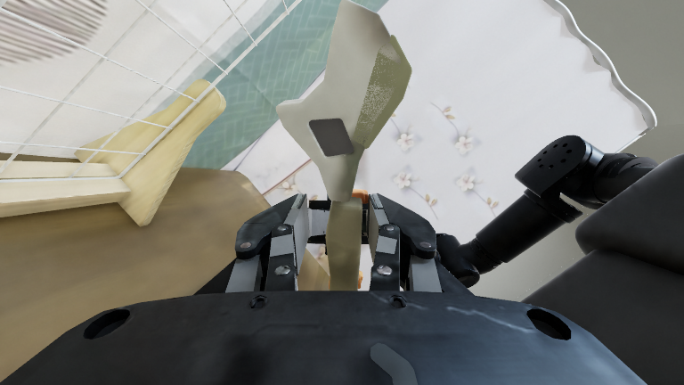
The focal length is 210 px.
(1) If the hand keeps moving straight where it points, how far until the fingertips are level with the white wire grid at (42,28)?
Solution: 0.037 m
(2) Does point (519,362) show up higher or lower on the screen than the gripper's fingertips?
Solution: lower
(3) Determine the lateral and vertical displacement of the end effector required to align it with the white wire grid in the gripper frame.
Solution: left 0.178 m and up 0.107 m
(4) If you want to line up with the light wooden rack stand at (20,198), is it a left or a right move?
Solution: left
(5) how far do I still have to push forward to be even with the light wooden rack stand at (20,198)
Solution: 0.054 m
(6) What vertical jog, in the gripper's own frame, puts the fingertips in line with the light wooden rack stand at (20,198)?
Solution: down 0.010 m
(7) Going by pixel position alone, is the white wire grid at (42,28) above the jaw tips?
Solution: yes
